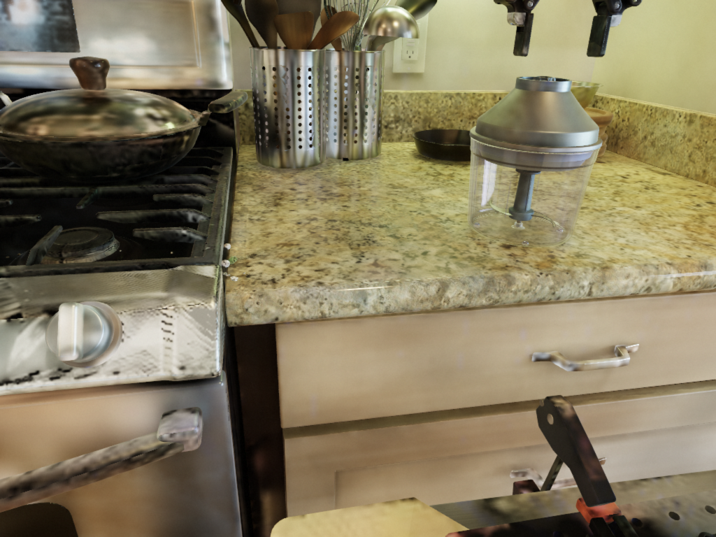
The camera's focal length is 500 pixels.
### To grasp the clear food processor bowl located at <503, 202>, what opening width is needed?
11.9 cm

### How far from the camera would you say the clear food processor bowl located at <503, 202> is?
52.8 cm

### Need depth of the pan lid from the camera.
57.0 cm

